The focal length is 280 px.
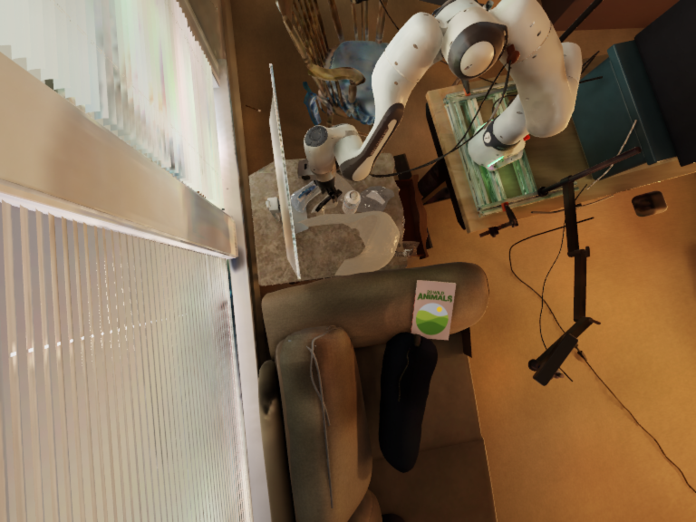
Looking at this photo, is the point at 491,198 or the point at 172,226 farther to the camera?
the point at 491,198

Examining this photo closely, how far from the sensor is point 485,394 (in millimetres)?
1798

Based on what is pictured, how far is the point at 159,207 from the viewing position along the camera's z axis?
651mm

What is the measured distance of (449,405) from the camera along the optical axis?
4.367 feet

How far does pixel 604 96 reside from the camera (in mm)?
1059

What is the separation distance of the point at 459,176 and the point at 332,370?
886 mm

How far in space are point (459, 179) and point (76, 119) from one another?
3.685 feet

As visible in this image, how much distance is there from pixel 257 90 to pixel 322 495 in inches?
83.08

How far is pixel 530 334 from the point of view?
6.090 feet

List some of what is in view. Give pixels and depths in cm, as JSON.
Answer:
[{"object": "curved translucent plastic sheet", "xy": [376, 254], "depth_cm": 117.7}, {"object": "rocking chair", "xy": [342, 73], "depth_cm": 117.8}, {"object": "sofa back cushion", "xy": [313, 412], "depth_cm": 87.8}, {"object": "animal book", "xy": [437, 302], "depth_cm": 109.9}, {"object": "monitor", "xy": [287, 219], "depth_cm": 89.3}, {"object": "black elongated cushion", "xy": [408, 397], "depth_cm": 101.9}]

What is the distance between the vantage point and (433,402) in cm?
132.1

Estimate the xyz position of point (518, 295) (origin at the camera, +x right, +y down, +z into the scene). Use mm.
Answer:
(1127, 230, 1871)

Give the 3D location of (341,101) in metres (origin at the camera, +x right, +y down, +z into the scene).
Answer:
(-0.033, -0.777, 1.385)

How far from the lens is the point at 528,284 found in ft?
6.18

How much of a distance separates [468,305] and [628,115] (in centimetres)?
87.0

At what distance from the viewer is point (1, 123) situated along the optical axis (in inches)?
13.03

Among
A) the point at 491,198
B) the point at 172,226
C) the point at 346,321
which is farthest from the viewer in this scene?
the point at 491,198

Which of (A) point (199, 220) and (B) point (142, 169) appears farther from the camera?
(A) point (199, 220)
